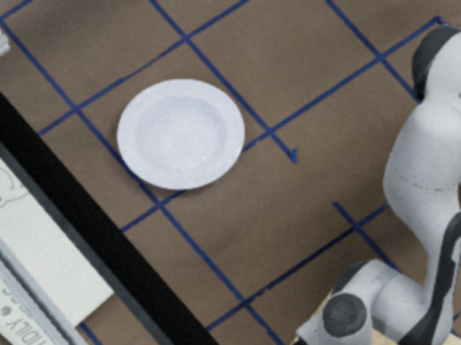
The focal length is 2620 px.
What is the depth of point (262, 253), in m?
4.462
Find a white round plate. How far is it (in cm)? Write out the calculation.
Location: (160, 145)
Edges: (117, 134), (244, 134)
Span in the image = 244 − 117 = 127 px
Physical span ≈ 22.0 cm
Depth = focal length × physical span / span in the image = 2620 × 22.0 / 127 = 453.9 cm
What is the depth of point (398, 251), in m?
4.457
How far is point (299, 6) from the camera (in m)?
4.691
